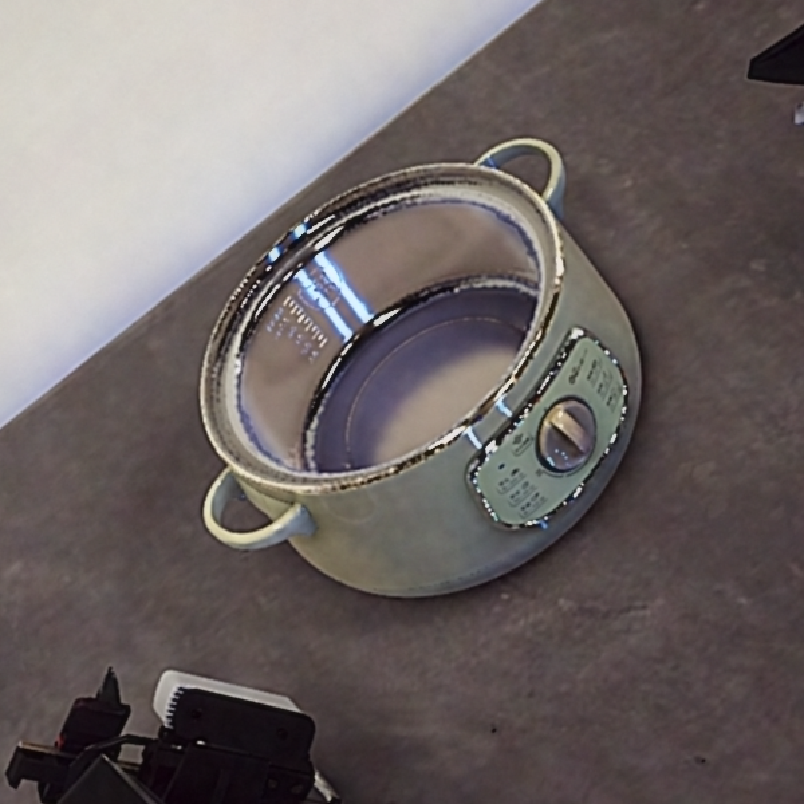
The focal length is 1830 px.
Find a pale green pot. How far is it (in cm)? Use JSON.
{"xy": [378, 394], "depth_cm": 115.1}
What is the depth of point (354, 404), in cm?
116.1
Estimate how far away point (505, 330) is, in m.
1.130
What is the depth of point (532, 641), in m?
1.044
